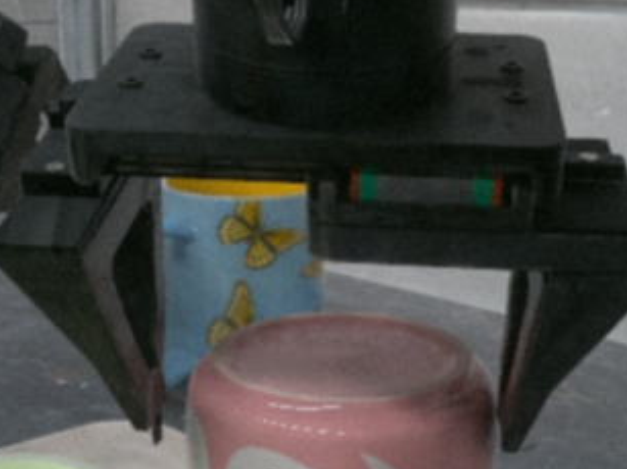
Measured from the camera, the point at <248, 68> is 0.214 metres away.
The z-distance from the camera to the point at <487, 262> is 0.220 metres.
The image puts the point at <411, 204> at a depth of 0.217 metres.
